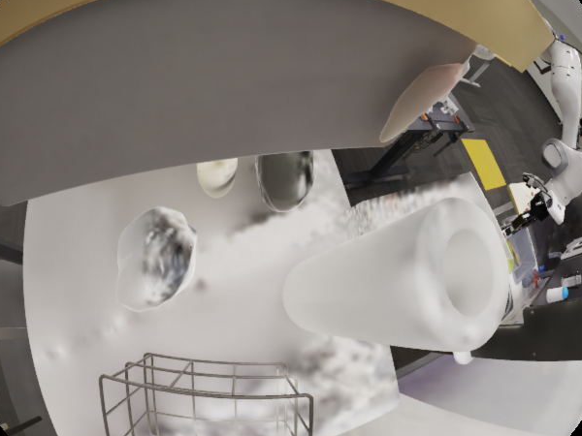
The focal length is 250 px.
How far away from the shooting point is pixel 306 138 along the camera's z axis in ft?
0.473

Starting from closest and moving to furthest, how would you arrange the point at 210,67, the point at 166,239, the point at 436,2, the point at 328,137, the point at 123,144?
the point at 436,2 → the point at 210,67 → the point at 123,144 → the point at 328,137 → the point at 166,239

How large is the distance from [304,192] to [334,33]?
17.3 cm

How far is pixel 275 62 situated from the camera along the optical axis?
0.084 meters

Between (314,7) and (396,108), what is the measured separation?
69 mm

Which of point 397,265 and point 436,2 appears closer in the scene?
point 436,2

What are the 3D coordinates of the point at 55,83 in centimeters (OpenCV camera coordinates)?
(-8.8, -5.0, 5.2)

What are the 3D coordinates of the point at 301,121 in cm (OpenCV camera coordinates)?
(0.6, -5.2, 12.7)

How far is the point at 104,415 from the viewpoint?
99 mm

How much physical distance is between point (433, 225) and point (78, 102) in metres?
0.148

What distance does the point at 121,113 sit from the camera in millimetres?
83

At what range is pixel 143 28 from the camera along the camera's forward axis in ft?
0.171

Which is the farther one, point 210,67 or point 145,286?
point 145,286

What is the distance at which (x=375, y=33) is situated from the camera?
7.6 centimetres

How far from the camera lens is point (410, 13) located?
6.7 cm

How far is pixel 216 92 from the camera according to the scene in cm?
9.2

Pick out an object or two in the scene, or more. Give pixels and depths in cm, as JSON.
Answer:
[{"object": "hollow cylinder", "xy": [415, 257], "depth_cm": 7.6}, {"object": "wire basket", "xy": [146, 387], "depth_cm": 11.8}]

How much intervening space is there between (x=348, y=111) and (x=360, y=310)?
0.105 metres
